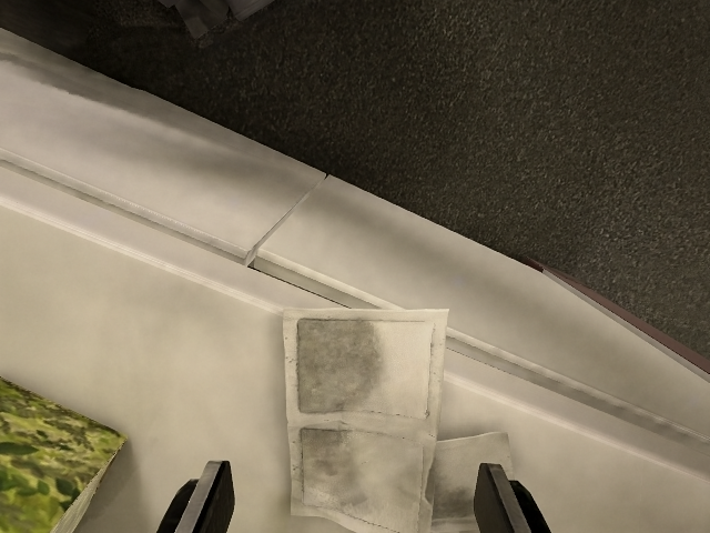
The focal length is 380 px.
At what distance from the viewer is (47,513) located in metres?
0.153

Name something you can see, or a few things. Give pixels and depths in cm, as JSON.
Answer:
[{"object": "packet", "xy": [395, 355], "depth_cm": 18.3}]

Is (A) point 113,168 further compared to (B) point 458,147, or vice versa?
(B) point 458,147

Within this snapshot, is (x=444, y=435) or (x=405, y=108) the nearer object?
(x=444, y=435)

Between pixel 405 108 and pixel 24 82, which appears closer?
pixel 24 82

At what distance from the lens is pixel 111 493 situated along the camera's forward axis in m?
0.214

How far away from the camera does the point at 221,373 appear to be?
191 mm

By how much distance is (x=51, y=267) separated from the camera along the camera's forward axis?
17.4 cm

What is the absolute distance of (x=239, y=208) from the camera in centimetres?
31.6

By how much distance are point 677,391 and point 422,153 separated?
78.4 cm

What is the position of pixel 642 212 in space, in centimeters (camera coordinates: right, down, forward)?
(81.2, -15.2, 107.7)

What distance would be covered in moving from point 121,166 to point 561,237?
1.118m

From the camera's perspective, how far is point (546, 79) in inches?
38.27

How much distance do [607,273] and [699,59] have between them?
581 mm

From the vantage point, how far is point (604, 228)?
108.9 centimetres

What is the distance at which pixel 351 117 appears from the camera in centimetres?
99.5

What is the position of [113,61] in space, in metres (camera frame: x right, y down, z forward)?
(-0.602, -0.511, 0.952)

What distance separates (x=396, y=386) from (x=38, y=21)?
4.139ft
